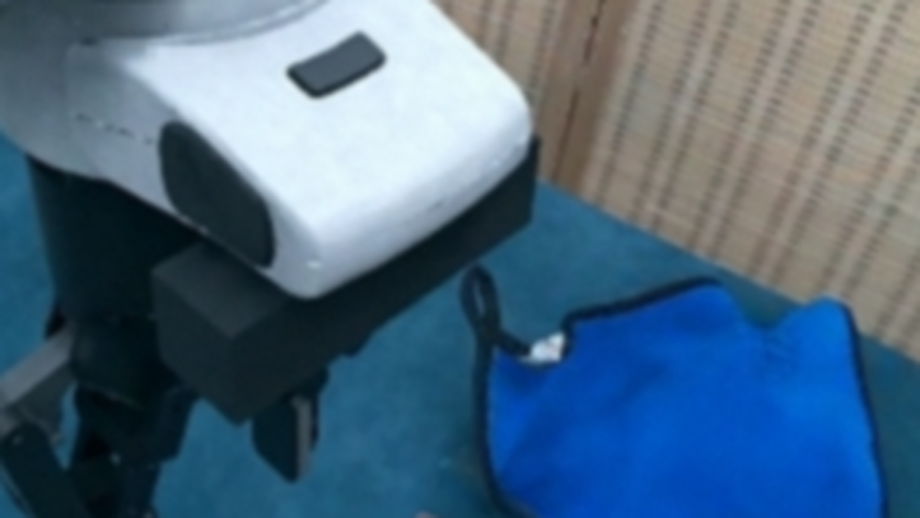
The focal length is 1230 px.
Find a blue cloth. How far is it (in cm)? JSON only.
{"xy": [729, 397], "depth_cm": 68.2}
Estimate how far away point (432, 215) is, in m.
0.239
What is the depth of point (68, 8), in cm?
23.9
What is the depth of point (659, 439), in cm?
66.5
